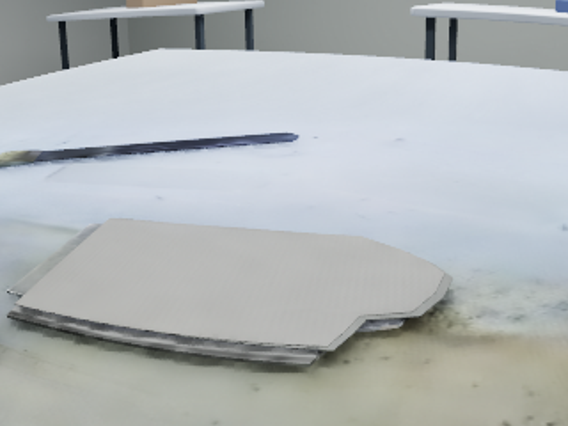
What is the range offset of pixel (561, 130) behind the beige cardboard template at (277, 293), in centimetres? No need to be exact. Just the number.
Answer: 18
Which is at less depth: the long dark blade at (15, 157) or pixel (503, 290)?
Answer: pixel (503, 290)
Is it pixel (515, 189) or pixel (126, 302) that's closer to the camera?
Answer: pixel (126, 302)
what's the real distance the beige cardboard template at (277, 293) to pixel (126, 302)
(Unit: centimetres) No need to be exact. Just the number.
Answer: 5
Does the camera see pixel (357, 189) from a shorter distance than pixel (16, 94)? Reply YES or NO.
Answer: YES
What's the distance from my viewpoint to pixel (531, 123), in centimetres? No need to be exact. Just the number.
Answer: 39
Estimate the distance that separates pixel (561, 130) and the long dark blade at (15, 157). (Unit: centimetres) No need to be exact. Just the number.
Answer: 40
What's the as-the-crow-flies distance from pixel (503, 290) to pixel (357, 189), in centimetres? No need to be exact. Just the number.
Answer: 11
